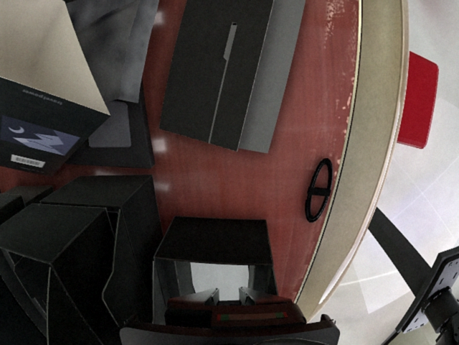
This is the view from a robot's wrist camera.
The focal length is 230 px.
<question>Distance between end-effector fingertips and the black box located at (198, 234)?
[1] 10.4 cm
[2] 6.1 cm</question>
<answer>2</answer>
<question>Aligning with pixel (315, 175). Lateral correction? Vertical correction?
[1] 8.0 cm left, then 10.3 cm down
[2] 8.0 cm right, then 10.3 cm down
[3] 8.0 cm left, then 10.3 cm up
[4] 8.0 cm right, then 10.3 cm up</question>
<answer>4</answer>
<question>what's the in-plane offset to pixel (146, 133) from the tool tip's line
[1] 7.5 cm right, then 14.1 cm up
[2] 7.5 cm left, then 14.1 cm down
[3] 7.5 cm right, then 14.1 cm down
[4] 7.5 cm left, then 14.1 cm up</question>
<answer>4</answer>
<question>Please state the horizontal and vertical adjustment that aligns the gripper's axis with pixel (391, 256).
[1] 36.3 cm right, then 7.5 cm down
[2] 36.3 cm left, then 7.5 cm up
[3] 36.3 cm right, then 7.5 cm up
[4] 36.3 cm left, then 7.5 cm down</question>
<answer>1</answer>
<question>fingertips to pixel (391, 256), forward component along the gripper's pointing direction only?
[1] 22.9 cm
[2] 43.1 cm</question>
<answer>1</answer>
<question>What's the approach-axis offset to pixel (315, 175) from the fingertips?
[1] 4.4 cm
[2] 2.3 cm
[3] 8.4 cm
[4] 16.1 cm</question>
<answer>2</answer>
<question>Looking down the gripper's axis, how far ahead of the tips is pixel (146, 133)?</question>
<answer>1.3 cm.</answer>
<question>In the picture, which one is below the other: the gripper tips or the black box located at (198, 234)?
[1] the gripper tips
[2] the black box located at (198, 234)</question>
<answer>1</answer>
